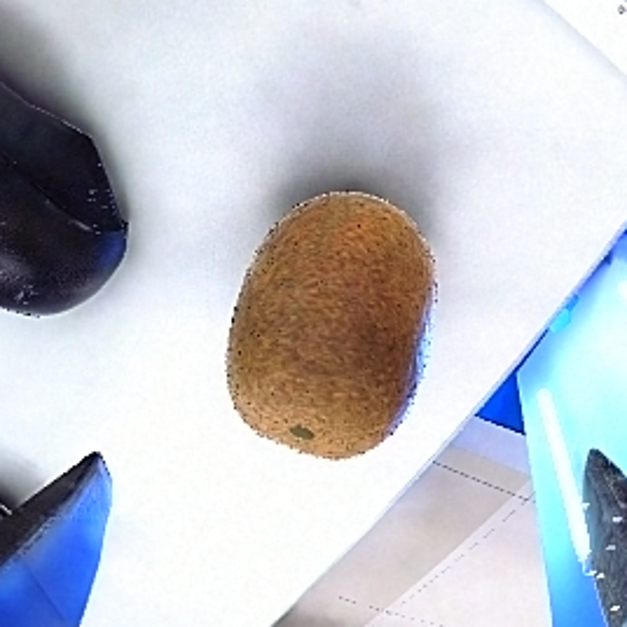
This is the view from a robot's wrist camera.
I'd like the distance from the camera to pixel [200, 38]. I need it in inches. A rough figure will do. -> Approx. 6 inches.
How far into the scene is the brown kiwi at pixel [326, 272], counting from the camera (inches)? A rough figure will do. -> Approx. 5 inches.
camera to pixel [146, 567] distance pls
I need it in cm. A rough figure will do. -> Approx. 28 centimetres.
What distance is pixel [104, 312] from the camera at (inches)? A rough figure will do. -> Approx. 8 inches.
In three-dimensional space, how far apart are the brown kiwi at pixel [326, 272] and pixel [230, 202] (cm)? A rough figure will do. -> Approx. 6 centimetres.
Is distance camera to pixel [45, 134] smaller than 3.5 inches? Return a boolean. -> False
